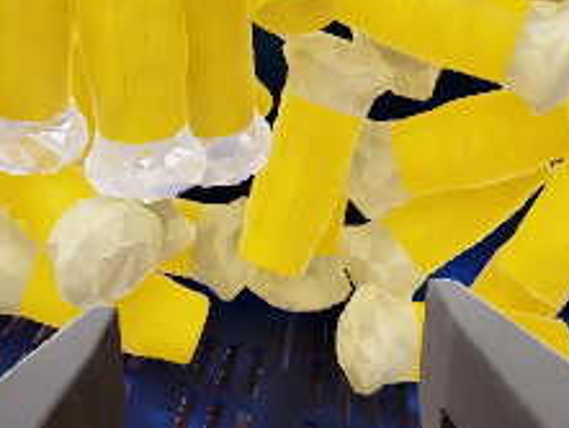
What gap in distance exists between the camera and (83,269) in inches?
9.18

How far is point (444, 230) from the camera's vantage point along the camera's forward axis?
276 millimetres

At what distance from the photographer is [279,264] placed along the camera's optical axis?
0.863 feet

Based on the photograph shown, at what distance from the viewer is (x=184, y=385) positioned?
0.258 metres

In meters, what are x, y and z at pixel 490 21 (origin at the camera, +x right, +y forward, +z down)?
(0.043, 0.241, -0.040)

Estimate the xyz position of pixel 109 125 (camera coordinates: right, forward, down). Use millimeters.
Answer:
(-36, 232, -18)

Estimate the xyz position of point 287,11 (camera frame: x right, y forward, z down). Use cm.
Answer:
(0.0, 22.3, -3.9)

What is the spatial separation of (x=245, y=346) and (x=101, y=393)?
17.5 centimetres

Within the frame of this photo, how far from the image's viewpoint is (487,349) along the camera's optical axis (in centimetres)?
9.1

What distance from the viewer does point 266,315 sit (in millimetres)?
295

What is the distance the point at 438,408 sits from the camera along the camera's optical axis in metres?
0.109

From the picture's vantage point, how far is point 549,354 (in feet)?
0.294

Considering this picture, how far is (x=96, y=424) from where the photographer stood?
103 mm
